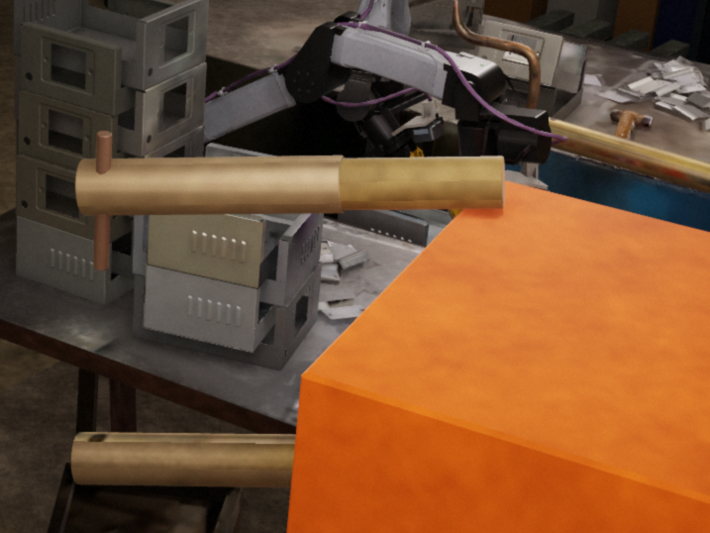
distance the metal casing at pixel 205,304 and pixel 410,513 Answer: 0.83 meters.
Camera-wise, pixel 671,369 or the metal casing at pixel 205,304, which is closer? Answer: Pixel 671,369.
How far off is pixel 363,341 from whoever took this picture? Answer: 1.39 meters.
